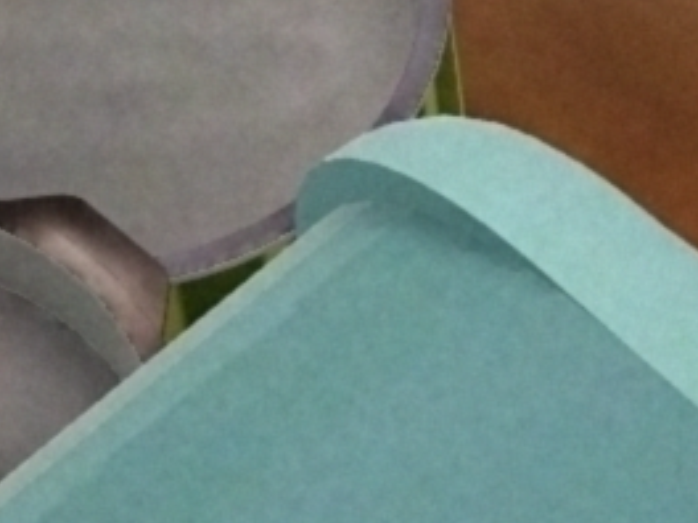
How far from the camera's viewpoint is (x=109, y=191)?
0.53 metres

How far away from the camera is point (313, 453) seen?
1.276ft

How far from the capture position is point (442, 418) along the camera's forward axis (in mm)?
388

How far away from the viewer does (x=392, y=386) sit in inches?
15.40

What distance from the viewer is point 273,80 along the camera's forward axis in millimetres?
537

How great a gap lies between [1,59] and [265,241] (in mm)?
39

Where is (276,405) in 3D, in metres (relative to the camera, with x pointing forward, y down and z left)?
(0.393, 0.010, 0.005)

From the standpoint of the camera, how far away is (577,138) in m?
0.58

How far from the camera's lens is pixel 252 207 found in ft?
1.74

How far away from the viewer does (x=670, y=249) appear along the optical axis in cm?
39.6

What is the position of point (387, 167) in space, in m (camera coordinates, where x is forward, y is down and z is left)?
(0.405, -0.007, -0.003)

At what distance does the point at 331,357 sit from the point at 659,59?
0.653 ft

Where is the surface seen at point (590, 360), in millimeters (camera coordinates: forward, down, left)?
(390, 7, -16)

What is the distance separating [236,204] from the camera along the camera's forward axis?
1.738 ft
